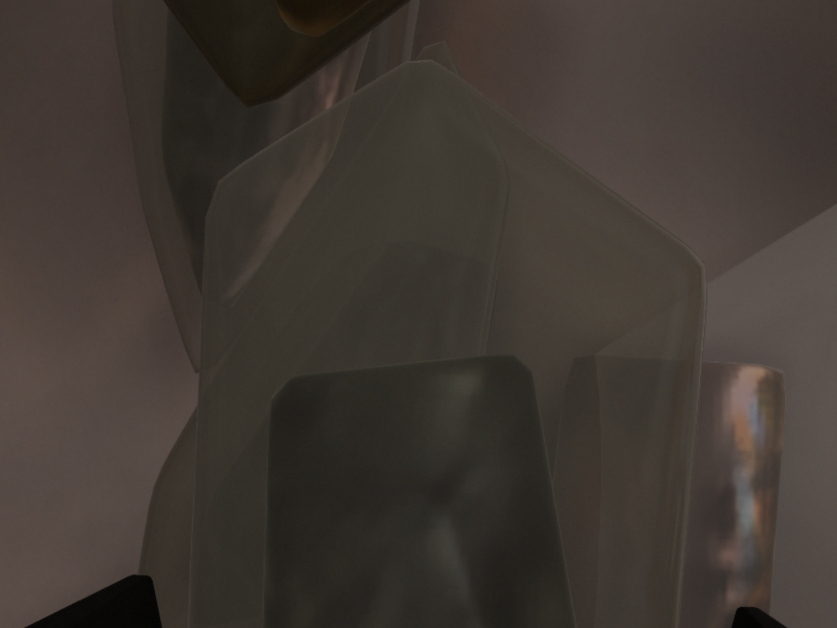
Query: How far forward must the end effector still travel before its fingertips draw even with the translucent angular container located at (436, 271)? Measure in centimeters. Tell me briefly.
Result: Looks like 1.8 cm.
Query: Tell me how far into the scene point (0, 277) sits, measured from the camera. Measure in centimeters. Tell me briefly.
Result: It's roughly 16.0 cm from the lens.
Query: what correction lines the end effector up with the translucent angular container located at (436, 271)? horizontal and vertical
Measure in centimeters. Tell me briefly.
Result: Adjust 0.1 cm left and 5.1 cm up.
